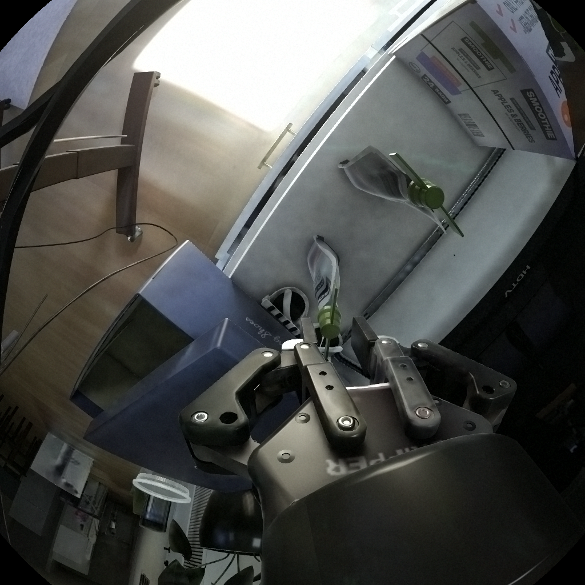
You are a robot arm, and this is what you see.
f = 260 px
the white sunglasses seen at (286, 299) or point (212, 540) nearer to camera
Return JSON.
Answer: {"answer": "white sunglasses seen at (286, 299)"}
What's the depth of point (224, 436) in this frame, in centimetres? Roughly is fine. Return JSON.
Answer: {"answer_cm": 7}
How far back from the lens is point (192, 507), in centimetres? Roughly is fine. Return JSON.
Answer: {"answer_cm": 98}
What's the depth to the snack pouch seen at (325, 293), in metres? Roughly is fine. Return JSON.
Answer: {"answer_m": 0.20}
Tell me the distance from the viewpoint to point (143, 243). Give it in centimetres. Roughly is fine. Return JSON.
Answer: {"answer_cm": 88}
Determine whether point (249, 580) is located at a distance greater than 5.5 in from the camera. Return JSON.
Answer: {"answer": true}
